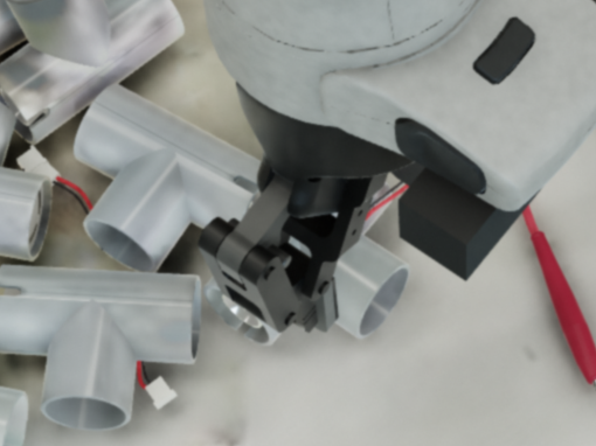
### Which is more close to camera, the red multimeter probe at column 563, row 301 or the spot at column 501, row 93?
Looks like the spot at column 501, row 93.

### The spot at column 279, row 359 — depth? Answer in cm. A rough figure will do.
The depth is 110cm.

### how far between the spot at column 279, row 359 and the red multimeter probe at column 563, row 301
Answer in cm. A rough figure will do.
My estimate is 11cm.

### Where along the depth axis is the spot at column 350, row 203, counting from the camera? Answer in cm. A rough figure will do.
I'd say 97cm.

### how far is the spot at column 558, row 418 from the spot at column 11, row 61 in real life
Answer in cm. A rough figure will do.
roughly 25cm

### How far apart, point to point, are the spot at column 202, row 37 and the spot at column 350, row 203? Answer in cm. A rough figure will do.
Around 21cm, point to point.

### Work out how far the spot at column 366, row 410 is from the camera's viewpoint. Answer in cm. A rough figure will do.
109cm, roughly.

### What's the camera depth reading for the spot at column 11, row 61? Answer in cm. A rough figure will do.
It's roughly 113cm from the lens.

